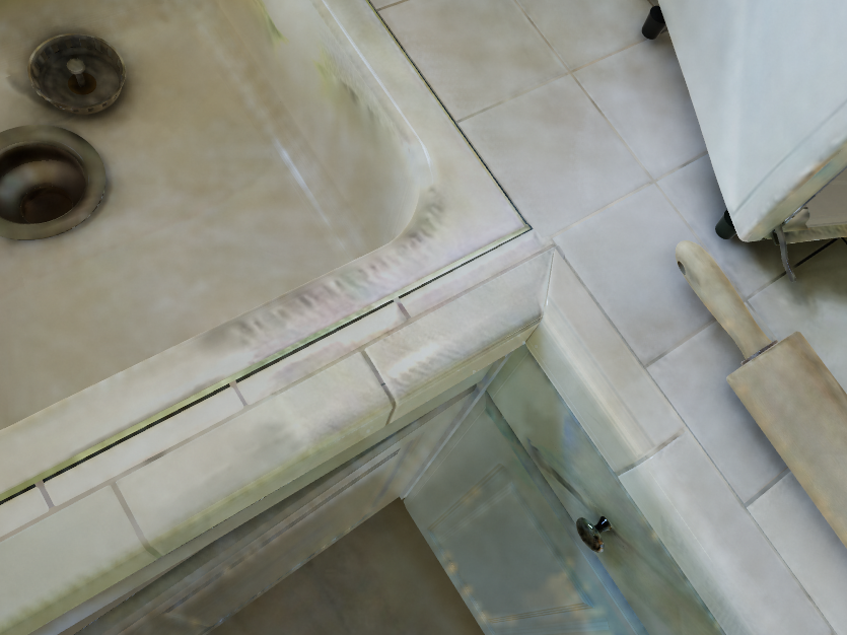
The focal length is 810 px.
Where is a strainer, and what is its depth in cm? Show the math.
Position in the image: (98, 73)
Edge pixels: (34, 50), (119, 93)
Apparent span = √((119 - 34)² + (93 - 50)²) = 95 px
Physical span ≈ 8.1 cm
Distance = focal length · physical span / apparent span = 810 · 8.1 / 95 = 69.1 cm
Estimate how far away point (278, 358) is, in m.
0.49
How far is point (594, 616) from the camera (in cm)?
78.4
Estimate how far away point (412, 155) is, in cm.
58.5
